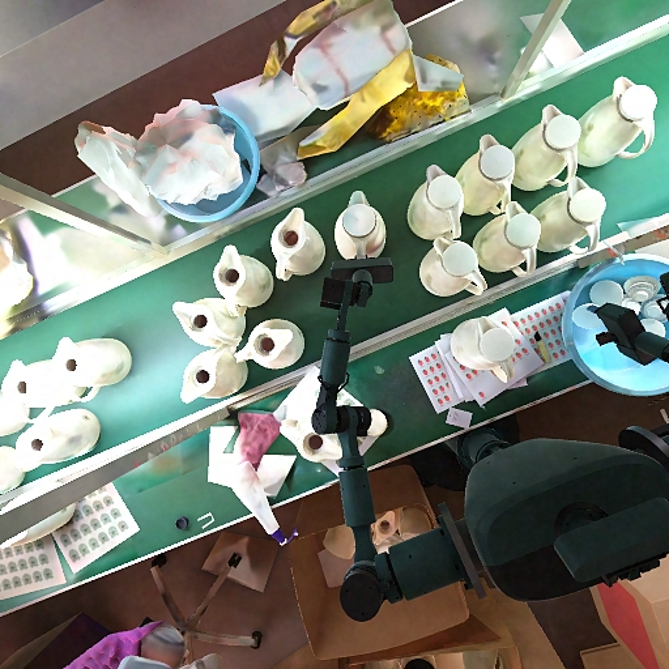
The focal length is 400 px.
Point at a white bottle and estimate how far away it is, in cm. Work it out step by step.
Location: (252, 499)
Edge pixels: (235, 466), (281, 543)
Span in pixels = sqrt((281 - 235)^2 + (543 - 466)^2) = 90 px
Actual span: about 26.9 cm
Distance from the camera = focal length * actual span / span in pixels = 400 * 26.9 / 90 = 119.6 cm
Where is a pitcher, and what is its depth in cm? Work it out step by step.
Location: (344, 243)
Edge pixels: (359, 190), (359, 258)
Span in pixels = 258 - 190 = 68 px
Actual span: about 17.4 cm
Distance from the camera = focal length * actual span / span in pixels = 400 * 17.4 / 68 = 102.4 cm
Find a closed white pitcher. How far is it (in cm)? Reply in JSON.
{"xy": [433, 267], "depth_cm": 108.3}
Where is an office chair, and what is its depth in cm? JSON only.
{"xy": [175, 646], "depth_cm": 153.3}
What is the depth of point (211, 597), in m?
1.897
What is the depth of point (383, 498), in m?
1.666
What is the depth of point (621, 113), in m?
1.007
